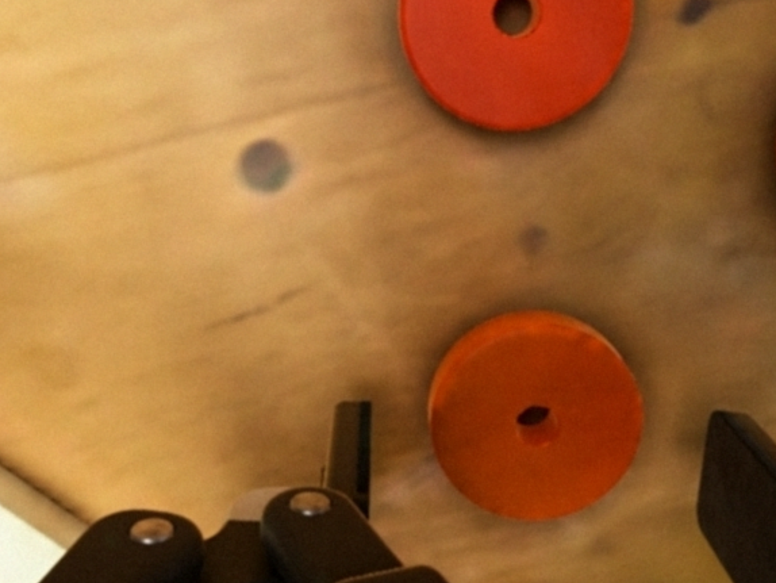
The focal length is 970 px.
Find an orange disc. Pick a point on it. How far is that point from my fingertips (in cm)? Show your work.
Where the fingertips would meet: pixel (532, 445), depth ~ 16.9 cm
Orange disc: pixel (587, 464), depth ~ 17.2 cm
Forward = object depth - fingertip depth = 17.2 - 16.9 = 0.3 cm
Right of the fingertips ~ 1.0 cm
Down from the fingertips ~ 0.4 cm
Distance = sqrt(forward**2 + right**2 + down**2) = sqrt(0.3**2 + 1.0**2 + 0.4**2) = 1.1 cm
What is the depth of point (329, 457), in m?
0.140
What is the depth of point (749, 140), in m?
0.167
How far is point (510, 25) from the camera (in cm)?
16.3
